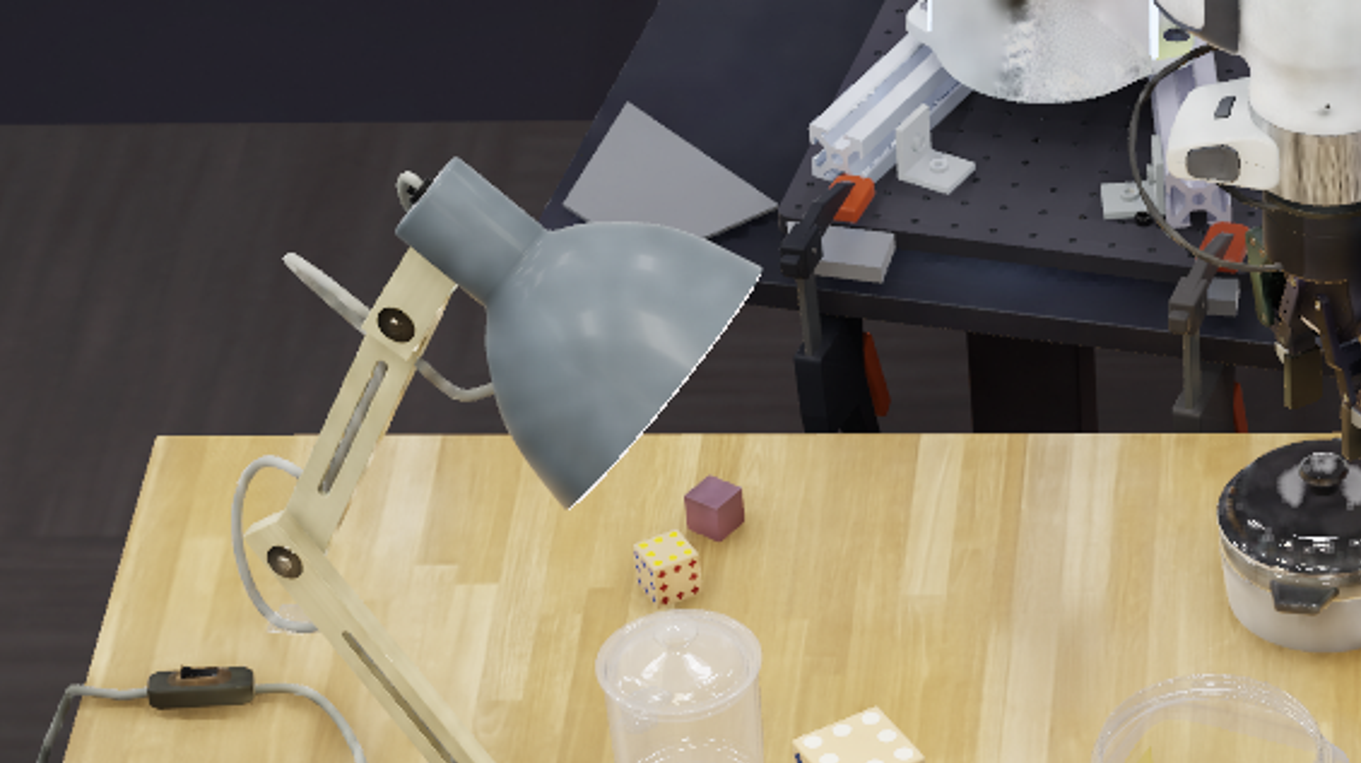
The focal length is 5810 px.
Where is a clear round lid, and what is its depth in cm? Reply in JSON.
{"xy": [682, 682], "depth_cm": 322.3}
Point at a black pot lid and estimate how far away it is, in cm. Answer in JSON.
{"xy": [1354, 513], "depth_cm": 334.4}
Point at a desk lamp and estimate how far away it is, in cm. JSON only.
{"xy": [560, 316], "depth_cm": 286.1}
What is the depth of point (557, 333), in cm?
286.0
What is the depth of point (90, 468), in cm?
483.7
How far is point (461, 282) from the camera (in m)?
2.90
